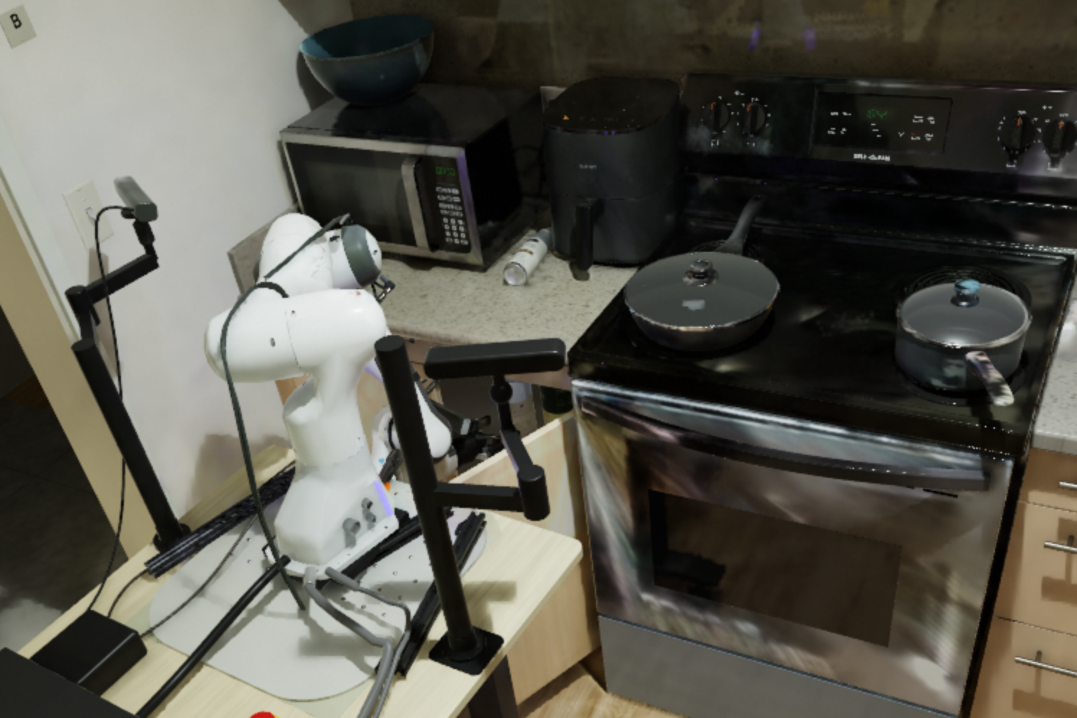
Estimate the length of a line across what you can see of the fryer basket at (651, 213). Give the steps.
Actual size ≈ 25.9 cm
Edges: (551, 230), (675, 221)
Apparent size = √((675 − 551)² + (230 − 221)²) = 124 px
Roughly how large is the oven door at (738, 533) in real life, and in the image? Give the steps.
Actual size ≈ 72.8 cm
Edges: (584, 500), (986, 586)
Apparent size = √((986 − 584)² + (586 − 500)²) = 411 px
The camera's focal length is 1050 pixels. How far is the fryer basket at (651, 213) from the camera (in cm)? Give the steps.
Depth = focal length × actual size / apparent size = 1050 × 25.9 / 124 = 219.3 cm
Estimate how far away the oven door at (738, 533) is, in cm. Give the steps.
Depth = focal length × actual size / apparent size = 1050 × 72.8 / 411 = 186.0 cm
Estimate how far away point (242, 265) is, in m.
2.276
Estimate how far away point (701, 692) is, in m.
2.242
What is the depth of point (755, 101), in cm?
199.0
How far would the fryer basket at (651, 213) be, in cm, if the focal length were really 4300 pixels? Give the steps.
Depth = focal length × actual size / apparent size = 4300 × 25.9 / 124 = 898.1 cm
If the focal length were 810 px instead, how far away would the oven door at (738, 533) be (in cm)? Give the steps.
Depth = focal length × actual size / apparent size = 810 × 72.8 / 411 = 143.5 cm
